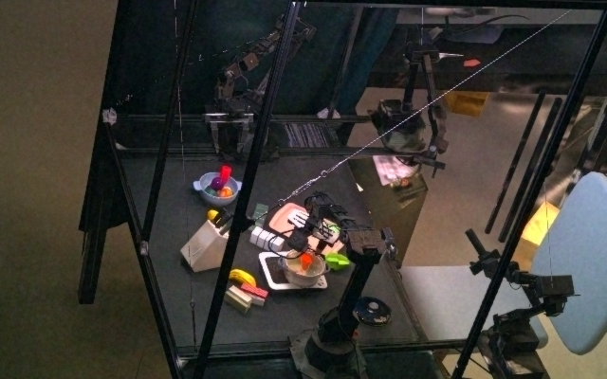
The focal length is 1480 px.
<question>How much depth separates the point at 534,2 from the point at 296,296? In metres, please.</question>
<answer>1.03 m.</answer>
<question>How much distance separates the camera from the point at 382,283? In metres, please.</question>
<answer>4.36 m.</answer>
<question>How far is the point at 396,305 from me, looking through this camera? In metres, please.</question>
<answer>4.30 m.</answer>
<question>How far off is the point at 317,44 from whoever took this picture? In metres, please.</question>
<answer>4.70 m.</answer>
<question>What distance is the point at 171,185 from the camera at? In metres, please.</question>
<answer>4.49 m.</answer>
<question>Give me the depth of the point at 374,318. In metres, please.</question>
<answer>4.21 m.</answer>
